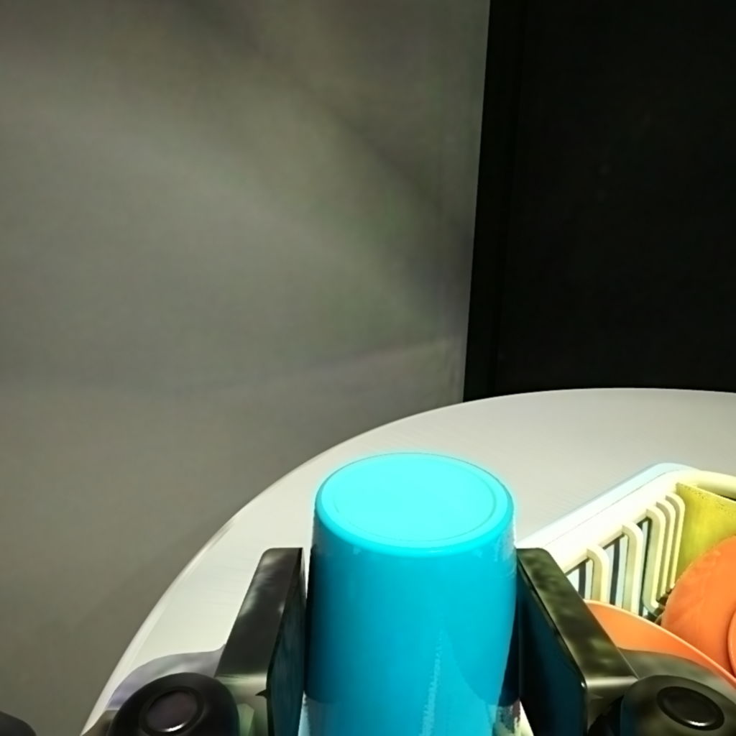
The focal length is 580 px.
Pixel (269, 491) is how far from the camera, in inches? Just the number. 18
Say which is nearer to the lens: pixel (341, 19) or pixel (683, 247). pixel (341, 19)
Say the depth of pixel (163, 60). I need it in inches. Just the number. 25
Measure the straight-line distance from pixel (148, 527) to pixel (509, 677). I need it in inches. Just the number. 30
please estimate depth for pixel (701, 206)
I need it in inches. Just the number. 38
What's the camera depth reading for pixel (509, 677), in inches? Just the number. 3
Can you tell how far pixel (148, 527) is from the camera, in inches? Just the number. 30
